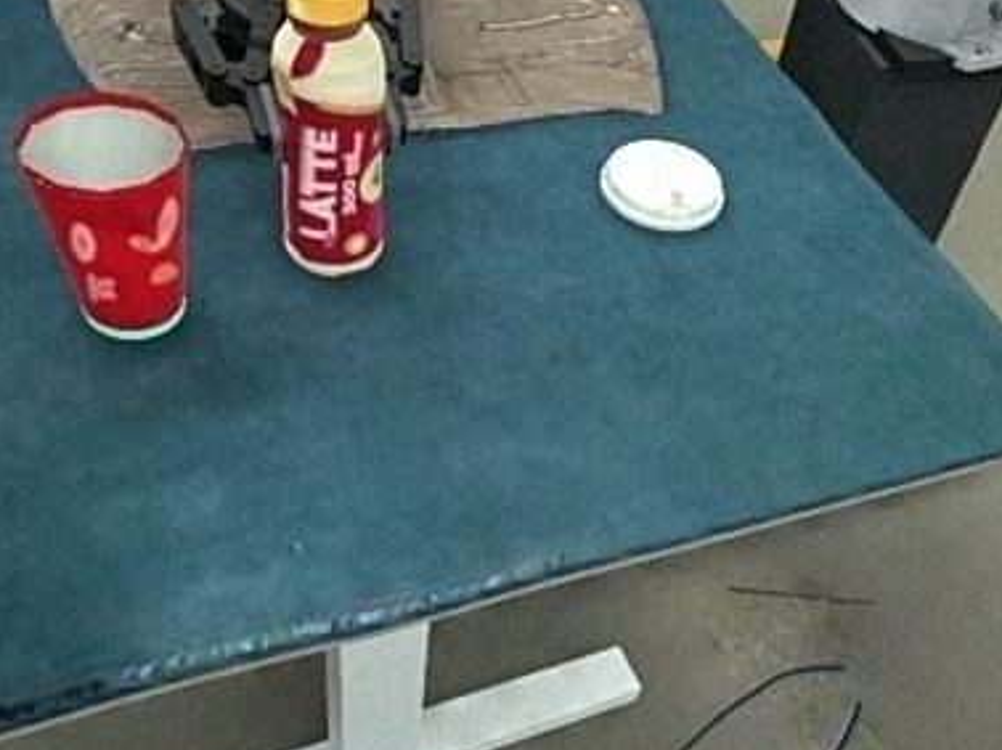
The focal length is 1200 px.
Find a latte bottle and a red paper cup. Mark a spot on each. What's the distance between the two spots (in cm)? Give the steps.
Latte bottle: at (316, 123), depth ≈ 60.7 cm
Red paper cup: at (112, 253), depth ≈ 57.7 cm
Gap in the image plane ≈ 11.6 cm
Depth gap = 60.7 − 57.7 = 3.0 cm
Distance = √(gap in the image plane² + depth gap²) = √(11.6² + 3.0²) = 12.0 cm
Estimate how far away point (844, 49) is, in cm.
97.9
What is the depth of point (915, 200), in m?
1.079
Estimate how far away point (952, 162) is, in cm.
105.8
